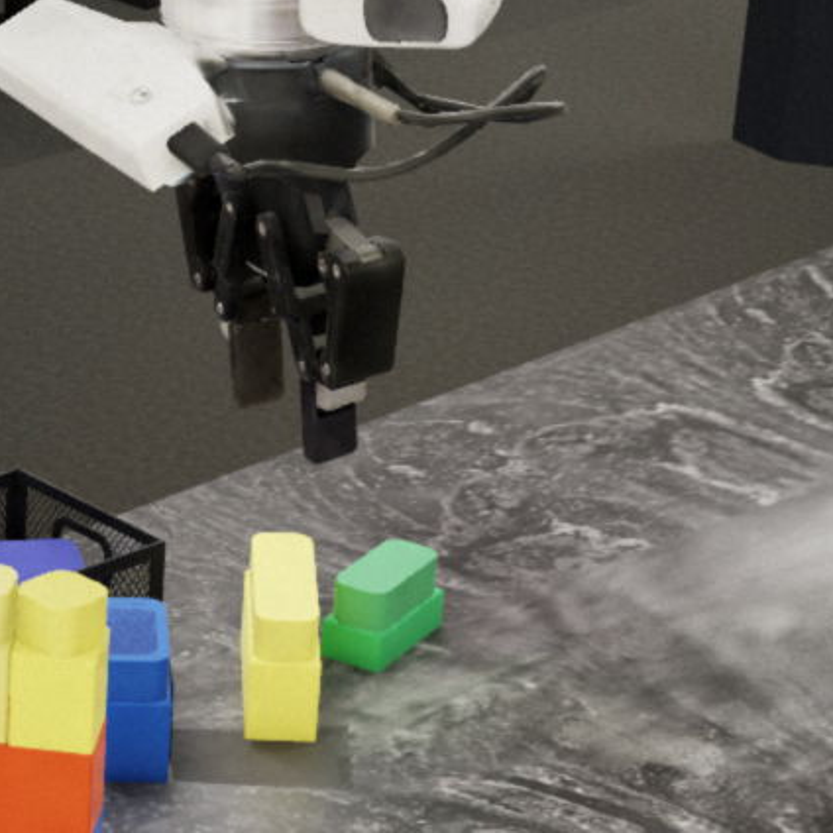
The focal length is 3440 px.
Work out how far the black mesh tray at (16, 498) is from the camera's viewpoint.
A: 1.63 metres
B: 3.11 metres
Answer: A
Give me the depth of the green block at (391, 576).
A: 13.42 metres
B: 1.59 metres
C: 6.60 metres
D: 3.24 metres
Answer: B
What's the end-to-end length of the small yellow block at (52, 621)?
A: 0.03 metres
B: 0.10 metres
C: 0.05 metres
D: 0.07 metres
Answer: D
